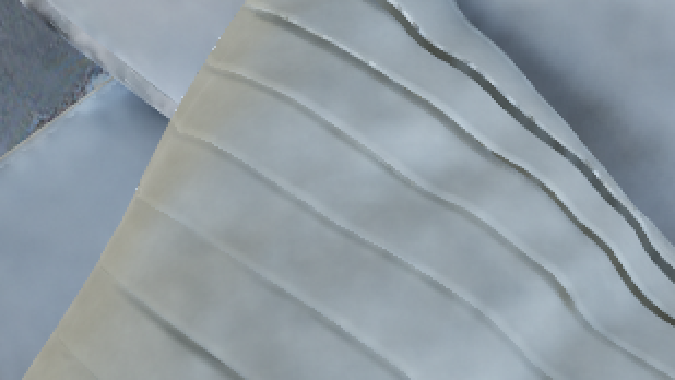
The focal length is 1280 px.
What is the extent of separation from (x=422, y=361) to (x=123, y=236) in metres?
0.06

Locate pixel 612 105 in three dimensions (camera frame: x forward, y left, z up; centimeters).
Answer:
(23.1, -5.0, 1.5)

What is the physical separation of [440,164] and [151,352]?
0.173 feet

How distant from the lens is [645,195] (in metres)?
0.24

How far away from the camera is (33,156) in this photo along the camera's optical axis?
32.6 centimetres

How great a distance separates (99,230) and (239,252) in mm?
132

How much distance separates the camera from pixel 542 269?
0.620 ft

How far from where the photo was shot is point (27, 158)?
326mm

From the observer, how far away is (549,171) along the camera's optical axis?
20.3 centimetres

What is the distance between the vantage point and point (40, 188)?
32.1cm

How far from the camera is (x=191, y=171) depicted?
0.690ft

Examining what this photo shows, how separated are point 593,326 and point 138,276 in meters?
0.07

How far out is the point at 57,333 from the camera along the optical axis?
216 mm

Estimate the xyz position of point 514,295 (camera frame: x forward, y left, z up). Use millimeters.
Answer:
(181, -25, -15)

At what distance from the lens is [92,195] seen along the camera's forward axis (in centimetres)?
32.5

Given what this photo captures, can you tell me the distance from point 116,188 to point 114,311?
129mm

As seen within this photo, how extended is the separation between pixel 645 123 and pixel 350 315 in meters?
0.08

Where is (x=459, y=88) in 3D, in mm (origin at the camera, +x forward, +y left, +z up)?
(214, -20, 17)
